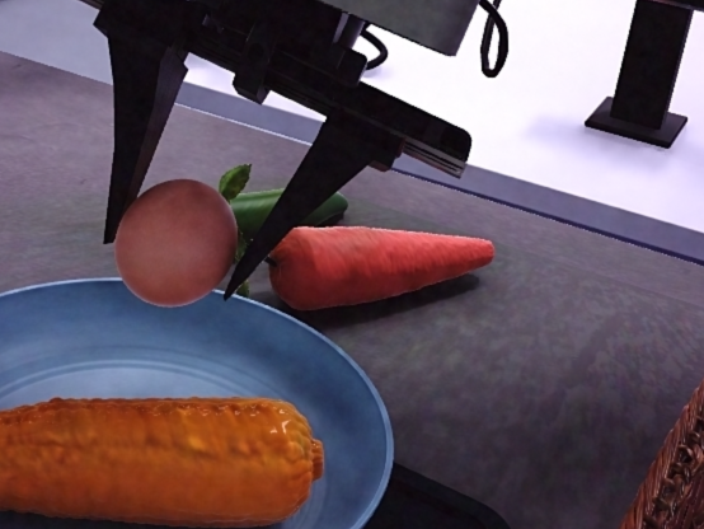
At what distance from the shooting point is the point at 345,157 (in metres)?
0.45

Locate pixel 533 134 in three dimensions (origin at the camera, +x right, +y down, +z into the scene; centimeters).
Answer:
(12.1, -8.7, 84.9)

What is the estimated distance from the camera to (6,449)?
433 mm

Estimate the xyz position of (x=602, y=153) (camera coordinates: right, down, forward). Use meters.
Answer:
(0.165, -0.073, 0.835)

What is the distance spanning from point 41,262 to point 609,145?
397 millimetres

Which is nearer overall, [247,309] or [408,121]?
[408,121]

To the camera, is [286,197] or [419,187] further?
[419,187]

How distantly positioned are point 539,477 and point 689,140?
40.9 centimetres

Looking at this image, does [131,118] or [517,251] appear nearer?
[131,118]

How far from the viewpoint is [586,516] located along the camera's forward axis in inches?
20.37

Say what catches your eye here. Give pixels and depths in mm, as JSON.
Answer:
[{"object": "carrot", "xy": [338, 260], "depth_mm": 609}, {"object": "egg", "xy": [182, 265], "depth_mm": 453}, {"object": "corn cob", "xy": [182, 448], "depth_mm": 433}]

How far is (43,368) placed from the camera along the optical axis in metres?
0.54

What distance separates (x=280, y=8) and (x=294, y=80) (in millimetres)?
34

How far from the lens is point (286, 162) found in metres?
0.78

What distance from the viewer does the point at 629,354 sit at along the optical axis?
0.63 m

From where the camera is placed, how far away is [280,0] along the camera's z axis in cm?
43.8

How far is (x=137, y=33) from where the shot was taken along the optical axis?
1.475 feet

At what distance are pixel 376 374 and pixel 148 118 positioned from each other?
183mm
